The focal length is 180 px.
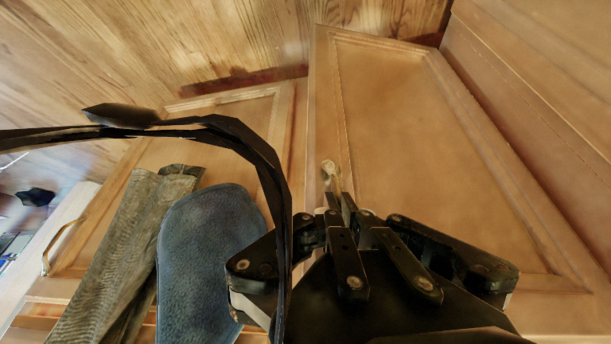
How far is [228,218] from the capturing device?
0.959 ft

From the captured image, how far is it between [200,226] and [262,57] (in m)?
0.588

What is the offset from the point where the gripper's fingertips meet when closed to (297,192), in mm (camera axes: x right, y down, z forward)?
(-42, 12, 185)

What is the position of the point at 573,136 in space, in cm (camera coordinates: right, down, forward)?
(33.4, -4.4, 22.8)

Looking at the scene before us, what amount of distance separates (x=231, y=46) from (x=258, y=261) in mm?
718

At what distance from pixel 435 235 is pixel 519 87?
0.365 m

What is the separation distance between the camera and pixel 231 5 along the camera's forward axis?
50.9 centimetres

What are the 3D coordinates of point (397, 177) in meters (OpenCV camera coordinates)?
(0.116, 0.007, 0.232)

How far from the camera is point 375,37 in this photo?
432mm

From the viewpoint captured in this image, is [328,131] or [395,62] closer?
[328,131]

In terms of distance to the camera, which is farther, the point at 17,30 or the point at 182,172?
the point at 17,30

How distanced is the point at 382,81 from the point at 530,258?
32.2 cm

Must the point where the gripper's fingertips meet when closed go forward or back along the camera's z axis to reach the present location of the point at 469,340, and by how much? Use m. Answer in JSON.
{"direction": "back", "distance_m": 0.136}

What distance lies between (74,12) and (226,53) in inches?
16.46

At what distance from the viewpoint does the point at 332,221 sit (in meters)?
0.110

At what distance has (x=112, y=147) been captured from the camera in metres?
1.060

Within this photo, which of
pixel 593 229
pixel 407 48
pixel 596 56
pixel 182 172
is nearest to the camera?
pixel 596 56

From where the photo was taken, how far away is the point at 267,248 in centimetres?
8.7

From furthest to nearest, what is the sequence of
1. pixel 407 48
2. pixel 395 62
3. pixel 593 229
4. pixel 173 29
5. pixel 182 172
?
pixel 173 29 → pixel 407 48 → pixel 395 62 → pixel 182 172 → pixel 593 229

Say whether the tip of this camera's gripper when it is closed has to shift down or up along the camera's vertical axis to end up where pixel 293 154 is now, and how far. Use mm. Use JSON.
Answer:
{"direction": "up", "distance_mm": 67}

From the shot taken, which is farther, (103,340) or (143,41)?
(143,41)

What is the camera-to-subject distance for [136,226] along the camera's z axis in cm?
29.9

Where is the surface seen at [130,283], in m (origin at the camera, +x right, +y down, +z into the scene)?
(-0.233, 0.149, 0.243)

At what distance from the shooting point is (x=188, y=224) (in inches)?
10.23

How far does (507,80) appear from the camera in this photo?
307 mm

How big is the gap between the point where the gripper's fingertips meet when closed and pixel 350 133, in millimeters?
129

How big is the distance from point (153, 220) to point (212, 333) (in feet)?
0.624
